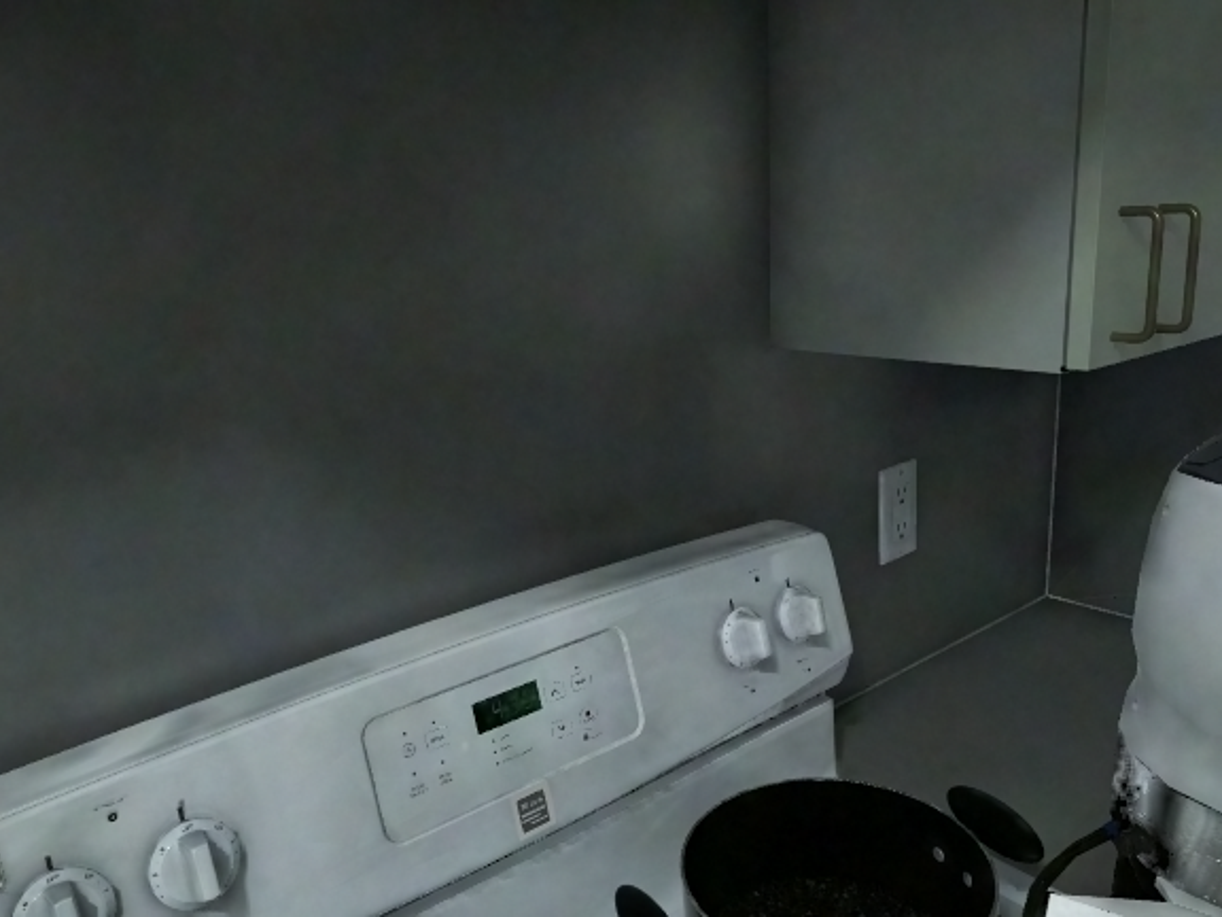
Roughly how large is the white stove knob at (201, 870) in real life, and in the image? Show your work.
Actual size ≈ 5.4 cm
Edge pixels: (163, 832), (224, 893)
Size in the image = sqrt((224 - 163)^2 + (893 - 832)^2) = 86 px
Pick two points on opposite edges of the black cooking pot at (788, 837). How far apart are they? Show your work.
Actual size ≈ 26.6 cm
Edge pixels: (683, 846), (1043, 846)
Size in the image = 1043 - 683 = 360 px
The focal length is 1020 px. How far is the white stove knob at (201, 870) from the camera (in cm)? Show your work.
Distance from the camera = focal length * actual size / size in the image = 1020 * 5.4 / 86 = 64.0 cm
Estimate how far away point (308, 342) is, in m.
0.72
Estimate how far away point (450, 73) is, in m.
0.76
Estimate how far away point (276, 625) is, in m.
0.74
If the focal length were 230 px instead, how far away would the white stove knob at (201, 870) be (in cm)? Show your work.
Distance from the camera = focal length * actual size / size in the image = 230 * 5.4 / 86 = 14.4 cm
